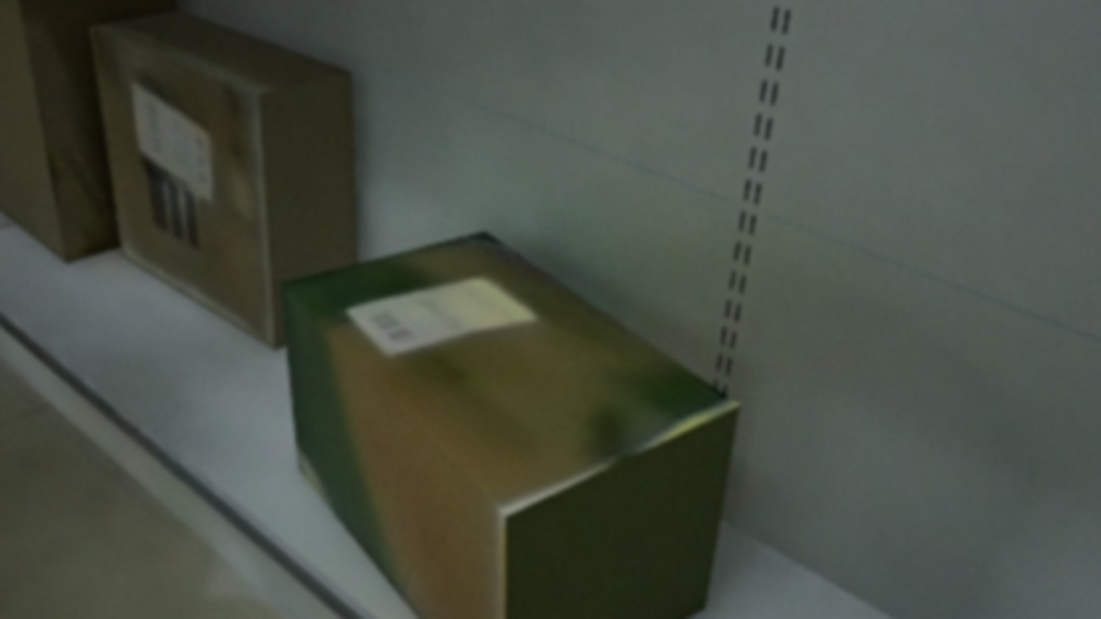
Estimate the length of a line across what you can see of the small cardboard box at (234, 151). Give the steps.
True size ~ 34.1 cm
Opposite edges: (216, 23), (262, 341)
Size in pixels = sqrt((262 - 216)**2 + (341 - 23)**2) = 321 px
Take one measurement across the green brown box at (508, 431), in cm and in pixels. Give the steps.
True size ~ 27.0 cm
Opposite edges: (362, 550), (632, 332)
Size in pixels = sqrt((632 - 362)**2 + (550 - 332)**2) = 347 px
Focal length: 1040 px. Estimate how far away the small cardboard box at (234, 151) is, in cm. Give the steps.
Depth = focal length * true size / size in pixels = 1040 * 34.1 / 321 = 110.5 cm
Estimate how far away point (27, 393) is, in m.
1.18
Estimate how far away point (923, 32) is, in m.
0.63
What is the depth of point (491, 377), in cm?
71.5
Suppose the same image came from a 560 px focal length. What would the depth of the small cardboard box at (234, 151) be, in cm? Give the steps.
Depth = focal length * true size / size in pixels = 560 * 34.1 / 321 = 59.5 cm
